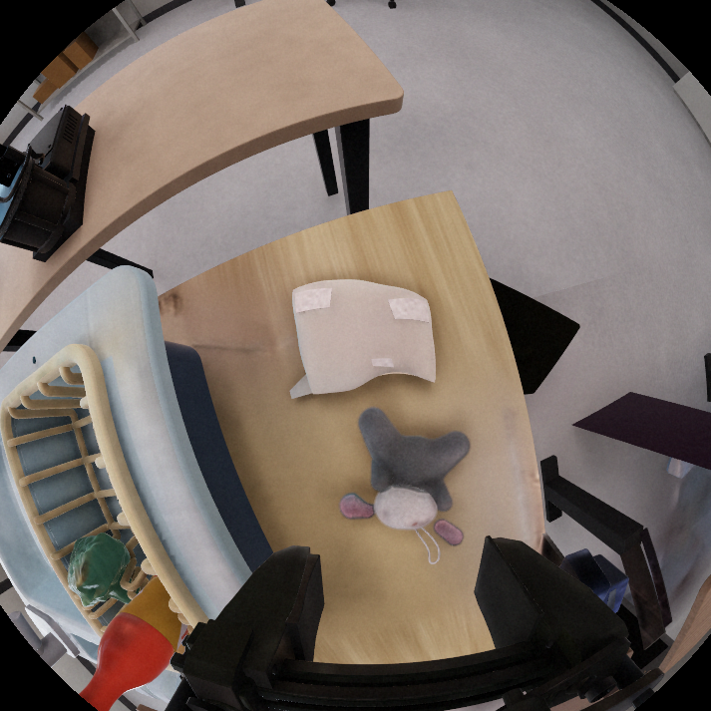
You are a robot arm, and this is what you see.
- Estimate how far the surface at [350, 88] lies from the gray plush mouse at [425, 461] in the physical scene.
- 12.4 in
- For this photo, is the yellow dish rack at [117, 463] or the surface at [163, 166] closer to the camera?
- the yellow dish rack at [117, 463]
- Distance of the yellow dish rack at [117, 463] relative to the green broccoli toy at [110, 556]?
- 3.5 in
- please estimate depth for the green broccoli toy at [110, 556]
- 4.0 in
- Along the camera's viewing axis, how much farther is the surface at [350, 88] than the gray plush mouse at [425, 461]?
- 2.3 in
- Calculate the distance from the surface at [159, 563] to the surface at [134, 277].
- 4.4 in
